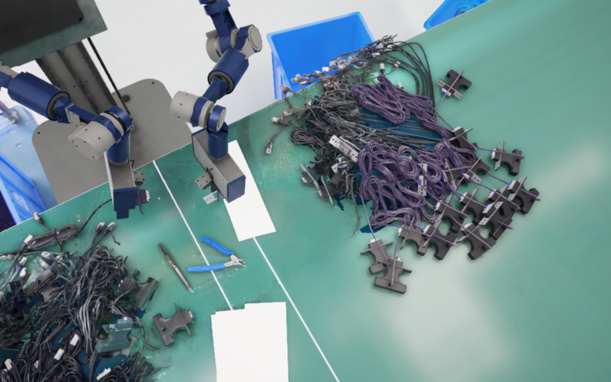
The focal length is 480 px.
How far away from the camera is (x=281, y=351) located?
1.087 metres

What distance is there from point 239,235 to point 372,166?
37.0 centimetres

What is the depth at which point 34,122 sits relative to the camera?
2.046 metres

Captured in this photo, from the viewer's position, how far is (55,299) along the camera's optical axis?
1077mm

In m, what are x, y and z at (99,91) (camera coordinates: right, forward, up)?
(-0.699, 1.641, 0.339)

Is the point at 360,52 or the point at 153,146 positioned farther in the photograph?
the point at 153,146

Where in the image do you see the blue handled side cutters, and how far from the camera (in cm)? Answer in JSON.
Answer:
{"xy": [233, 262], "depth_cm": 117.0}

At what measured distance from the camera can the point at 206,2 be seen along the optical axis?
106.5 cm

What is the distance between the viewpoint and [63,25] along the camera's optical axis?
1049 millimetres

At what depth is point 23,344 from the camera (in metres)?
1.022

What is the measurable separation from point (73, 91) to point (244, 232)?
833 mm

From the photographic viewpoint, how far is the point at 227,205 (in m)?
1.242

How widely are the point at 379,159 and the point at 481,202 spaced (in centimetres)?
29.7

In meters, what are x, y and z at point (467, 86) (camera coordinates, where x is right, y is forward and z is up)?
(0.467, 1.394, 0.300)

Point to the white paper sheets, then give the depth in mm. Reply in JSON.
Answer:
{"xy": [230, 351], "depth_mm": 1086}

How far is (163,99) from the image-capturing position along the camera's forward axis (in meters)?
1.844

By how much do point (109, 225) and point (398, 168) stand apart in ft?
2.385

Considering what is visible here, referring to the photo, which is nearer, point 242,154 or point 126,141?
point 126,141

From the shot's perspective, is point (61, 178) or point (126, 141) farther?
point (61, 178)
